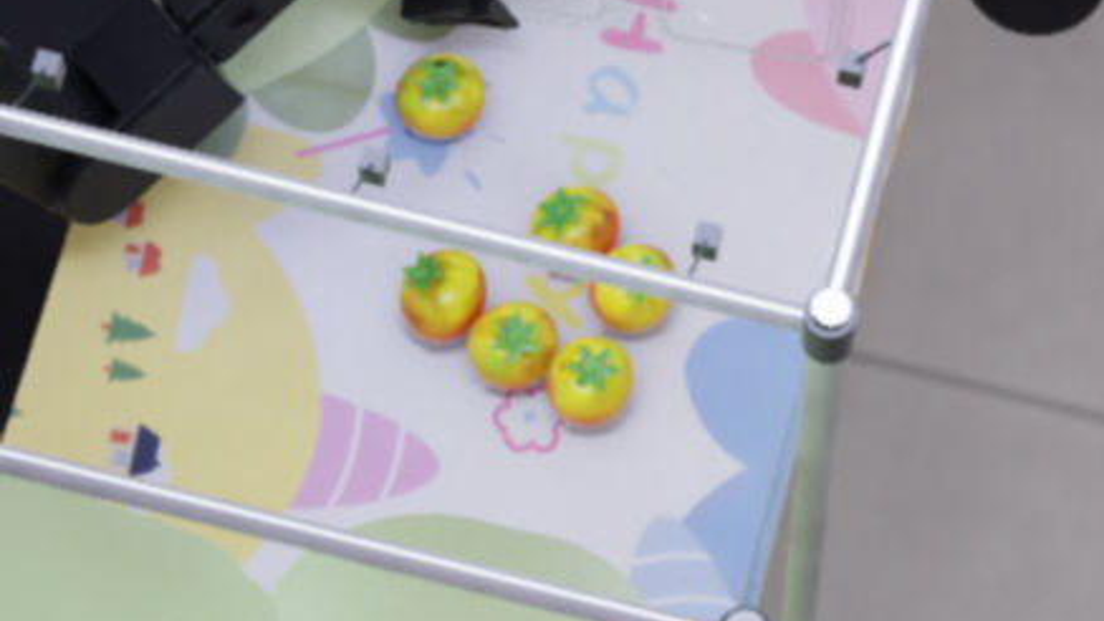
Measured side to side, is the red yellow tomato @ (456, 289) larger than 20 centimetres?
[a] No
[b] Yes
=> a
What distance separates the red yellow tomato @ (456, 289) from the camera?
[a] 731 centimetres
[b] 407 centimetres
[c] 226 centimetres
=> b
